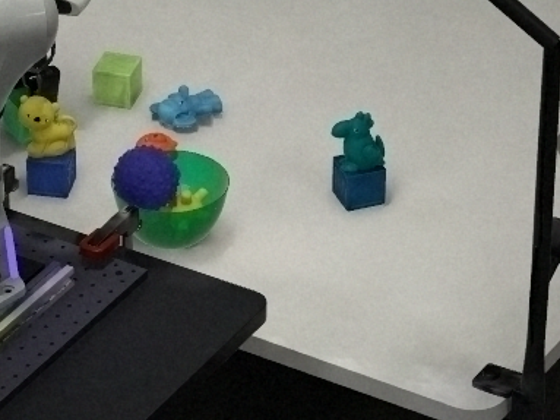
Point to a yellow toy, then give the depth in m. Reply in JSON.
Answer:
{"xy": [53, 142], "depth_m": 4.500}

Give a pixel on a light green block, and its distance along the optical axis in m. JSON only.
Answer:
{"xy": [114, 91], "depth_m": 4.704}

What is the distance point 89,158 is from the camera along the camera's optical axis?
460.7 cm

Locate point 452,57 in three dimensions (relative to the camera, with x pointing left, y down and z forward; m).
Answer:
(-0.241, -0.212, 4.839)

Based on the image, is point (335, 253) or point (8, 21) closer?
point (8, 21)

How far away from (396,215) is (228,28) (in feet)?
1.758

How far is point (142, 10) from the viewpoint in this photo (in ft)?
16.222

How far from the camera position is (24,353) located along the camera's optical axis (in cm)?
401.5

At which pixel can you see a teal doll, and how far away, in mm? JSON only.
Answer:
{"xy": [370, 150], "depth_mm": 4467}

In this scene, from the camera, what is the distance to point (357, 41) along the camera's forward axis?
15.994ft

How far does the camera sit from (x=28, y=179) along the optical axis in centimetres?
451.5

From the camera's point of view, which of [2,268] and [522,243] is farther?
[522,243]

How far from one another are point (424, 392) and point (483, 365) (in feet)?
0.307

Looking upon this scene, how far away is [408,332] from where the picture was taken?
4271 millimetres

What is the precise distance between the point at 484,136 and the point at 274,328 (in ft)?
1.760

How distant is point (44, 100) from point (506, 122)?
0.648m

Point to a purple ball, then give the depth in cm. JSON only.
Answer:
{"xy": [160, 174], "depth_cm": 437.2}

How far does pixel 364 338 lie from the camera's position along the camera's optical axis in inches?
167.69

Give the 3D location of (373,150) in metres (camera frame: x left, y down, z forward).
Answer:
(-0.121, -0.077, 4.469)

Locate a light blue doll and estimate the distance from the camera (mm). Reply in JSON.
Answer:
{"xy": [176, 110], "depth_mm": 4657}

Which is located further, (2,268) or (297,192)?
(297,192)

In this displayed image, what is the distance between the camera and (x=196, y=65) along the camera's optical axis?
481.7cm

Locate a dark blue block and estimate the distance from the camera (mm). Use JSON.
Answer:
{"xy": [373, 188], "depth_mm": 4497}
